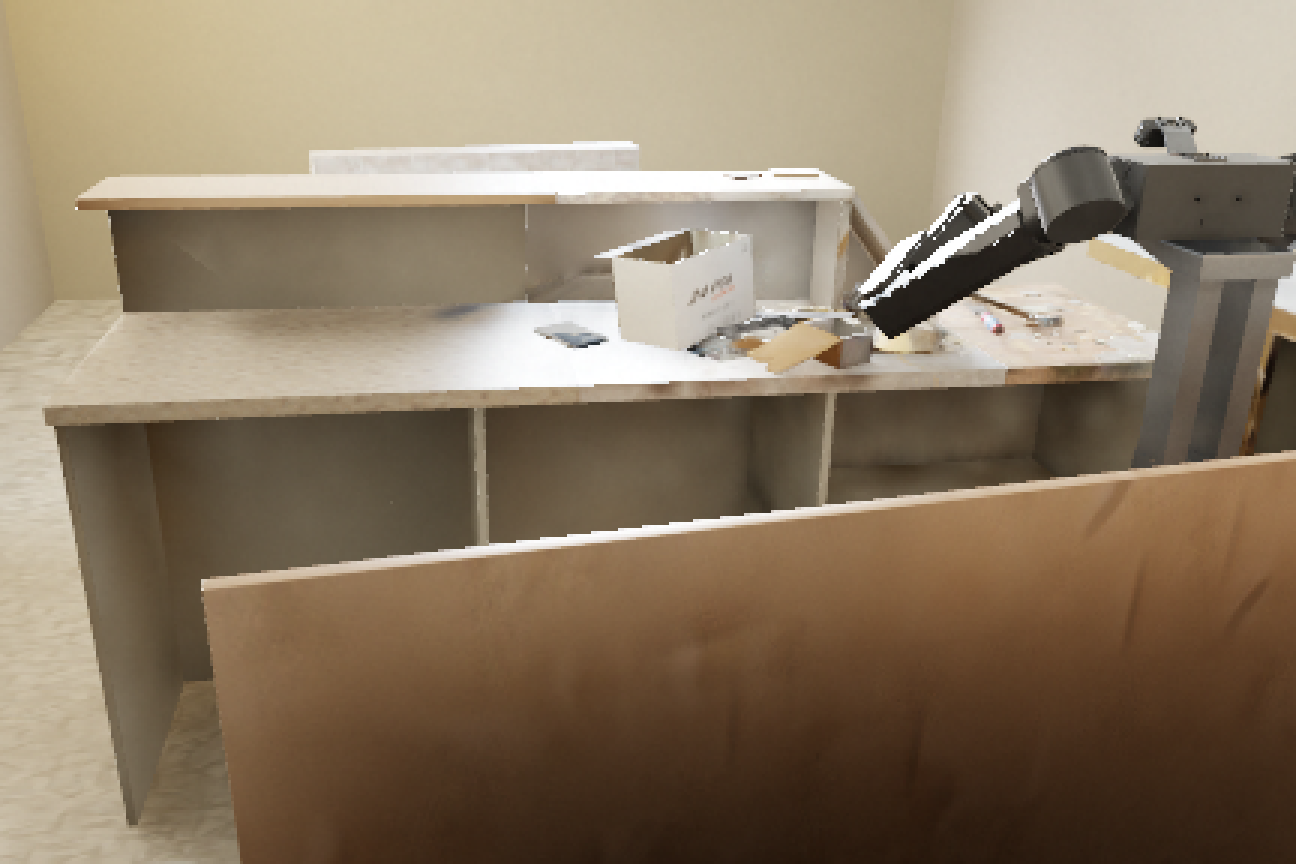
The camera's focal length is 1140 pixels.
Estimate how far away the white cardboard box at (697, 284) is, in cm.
244.1
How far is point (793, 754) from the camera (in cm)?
109.9
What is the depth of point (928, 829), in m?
1.19
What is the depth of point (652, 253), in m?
2.39
